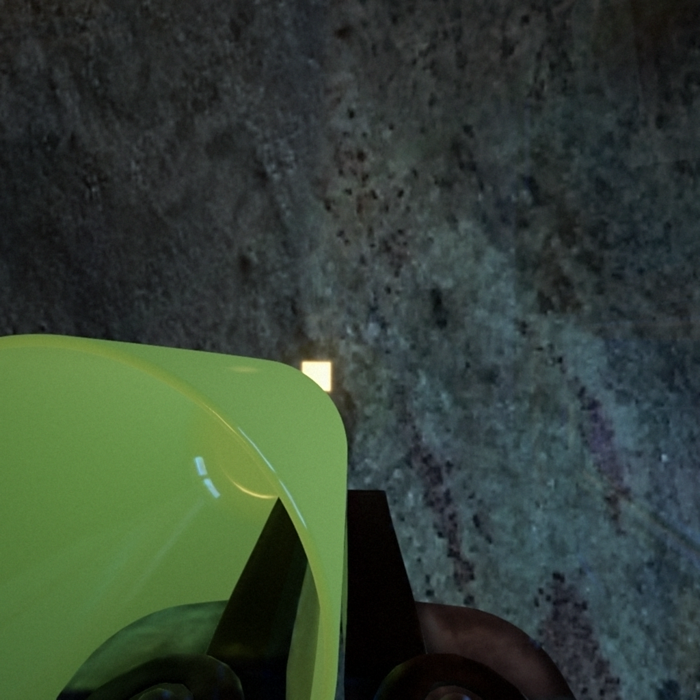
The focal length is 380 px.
**Question:** Next, the distance between the surface at 192,698 and the surface at 182,645. Answer in inches.
**Answer:** 0.5 in.

**Question:** Depth estimate for the surface at 182,645, please.
a) 1.4 in
b) 2.4 in
c) 0.9 in
**Answer:** a

**Question:** Taking 0.8 in as the threshold, is the surface at 270,552 beyond it from the camera?
a) Yes
b) No
**Answer:** a

